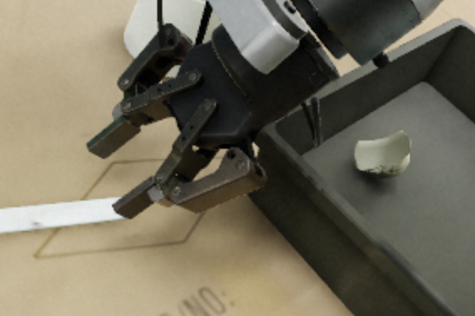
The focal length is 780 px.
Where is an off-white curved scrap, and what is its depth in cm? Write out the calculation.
Pixel: (393, 156)
Opposite edges: (354, 164), (409, 150)
Apparent size = √((409 - 354)² + (164 - 150)²) = 57 px
Physical size ≈ 5.3 cm
Depth = focal length × physical size / apparent size = 780 × 5.3 / 57 = 72.5 cm
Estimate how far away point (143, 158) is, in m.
0.646
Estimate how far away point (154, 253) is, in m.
0.587
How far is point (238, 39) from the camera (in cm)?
42.6
